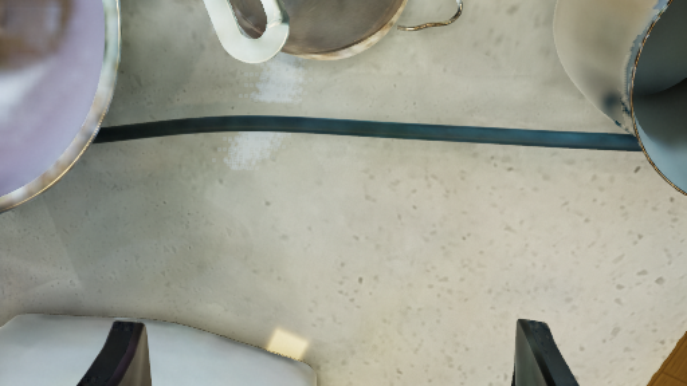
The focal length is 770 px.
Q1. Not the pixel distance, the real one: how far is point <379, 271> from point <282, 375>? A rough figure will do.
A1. roughly 8 centimetres

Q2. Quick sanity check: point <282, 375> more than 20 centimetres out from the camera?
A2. yes

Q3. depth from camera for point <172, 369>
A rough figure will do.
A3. roughly 40 centimetres

